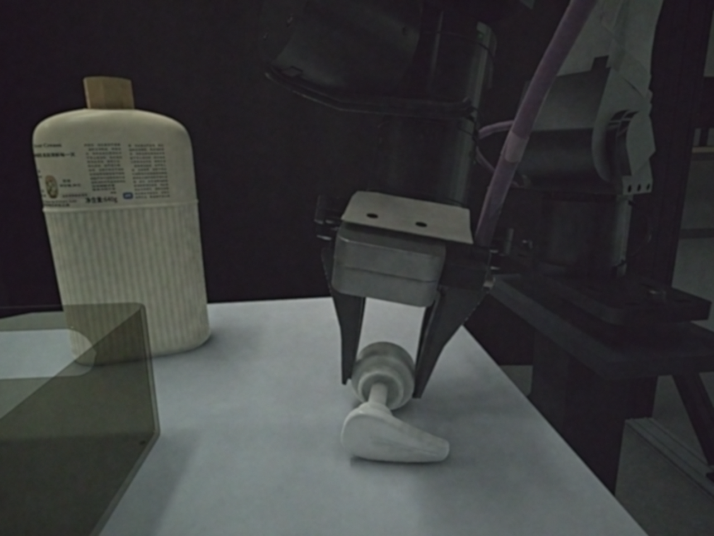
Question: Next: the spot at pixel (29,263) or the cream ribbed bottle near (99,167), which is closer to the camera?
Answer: the cream ribbed bottle near (99,167)

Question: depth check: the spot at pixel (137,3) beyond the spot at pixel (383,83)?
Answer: yep

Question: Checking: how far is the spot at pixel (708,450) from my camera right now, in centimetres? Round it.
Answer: 100 cm

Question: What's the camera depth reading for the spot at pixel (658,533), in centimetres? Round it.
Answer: 90 cm

